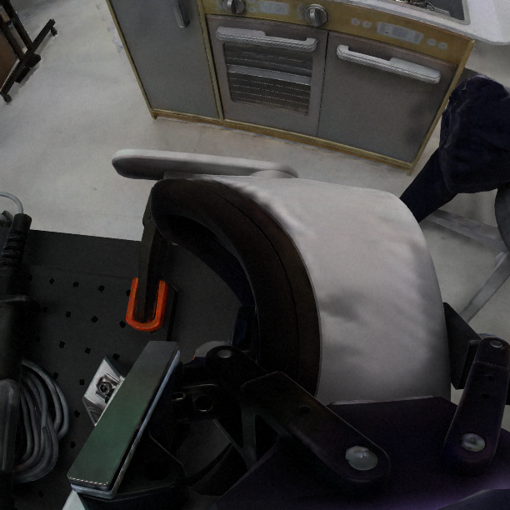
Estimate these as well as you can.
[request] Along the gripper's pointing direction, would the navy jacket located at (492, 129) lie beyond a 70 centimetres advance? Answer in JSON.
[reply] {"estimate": false}
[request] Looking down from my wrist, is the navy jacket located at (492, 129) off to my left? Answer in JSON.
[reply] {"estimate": false}
